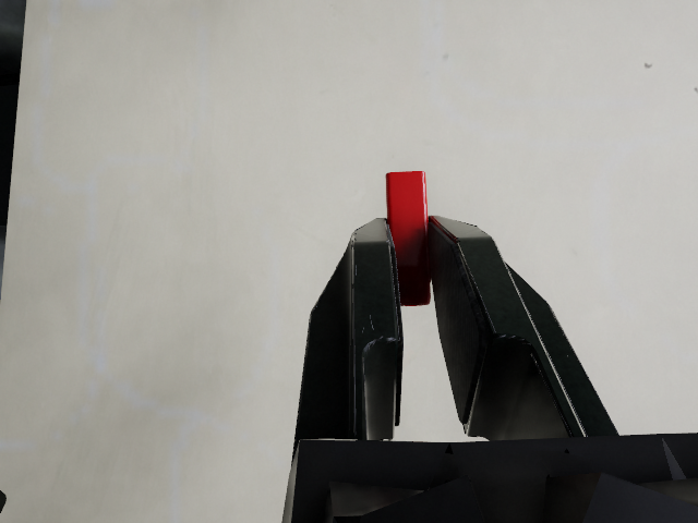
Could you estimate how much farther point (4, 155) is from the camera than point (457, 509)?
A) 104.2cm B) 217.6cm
A)
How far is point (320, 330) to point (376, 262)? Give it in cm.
1.6cm
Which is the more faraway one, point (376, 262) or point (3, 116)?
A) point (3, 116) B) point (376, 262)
A)
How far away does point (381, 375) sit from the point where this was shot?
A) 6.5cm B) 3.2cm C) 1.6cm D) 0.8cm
A)
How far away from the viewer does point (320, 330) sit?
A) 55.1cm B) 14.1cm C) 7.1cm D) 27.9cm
C)
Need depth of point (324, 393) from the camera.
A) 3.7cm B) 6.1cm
B)
